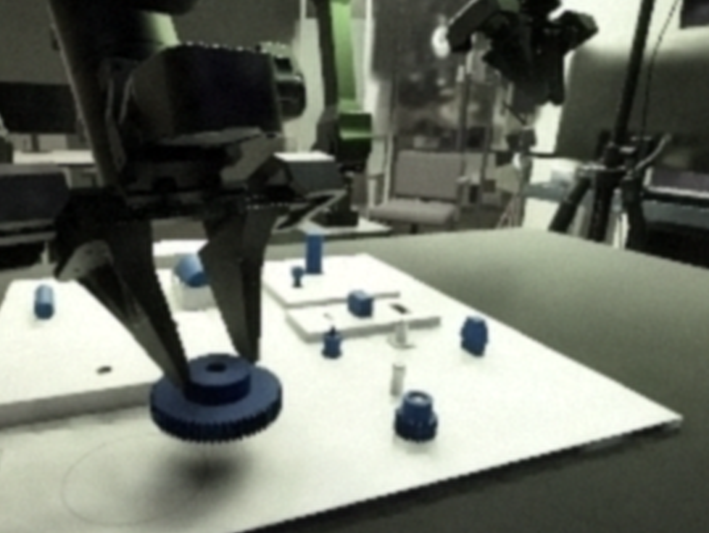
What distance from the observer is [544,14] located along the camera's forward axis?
58.5 cm

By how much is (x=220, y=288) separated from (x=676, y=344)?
1.216 ft

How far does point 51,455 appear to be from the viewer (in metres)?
0.234

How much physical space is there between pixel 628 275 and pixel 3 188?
25.03 inches

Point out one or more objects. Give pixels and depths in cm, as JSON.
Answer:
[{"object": "large blue gear", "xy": [222, 410], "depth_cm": 22.5}]

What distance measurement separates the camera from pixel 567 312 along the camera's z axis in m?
0.504

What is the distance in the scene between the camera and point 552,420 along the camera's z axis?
30.5 centimetres

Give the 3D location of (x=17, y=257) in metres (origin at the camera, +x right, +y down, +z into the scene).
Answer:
(-0.154, -0.004, 0.220)

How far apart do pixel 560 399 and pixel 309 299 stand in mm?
208

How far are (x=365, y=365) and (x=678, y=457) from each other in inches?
6.94

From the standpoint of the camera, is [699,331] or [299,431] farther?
[699,331]

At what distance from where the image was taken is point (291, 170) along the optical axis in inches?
10.54

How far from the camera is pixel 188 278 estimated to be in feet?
1.403

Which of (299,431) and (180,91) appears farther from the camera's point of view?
(299,431)

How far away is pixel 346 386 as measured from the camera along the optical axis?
0.323 m

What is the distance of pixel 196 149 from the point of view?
23.7 cm

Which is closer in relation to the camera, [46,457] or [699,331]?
[46,457]

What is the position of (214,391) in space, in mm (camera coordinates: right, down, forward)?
(-65, 56, 225)
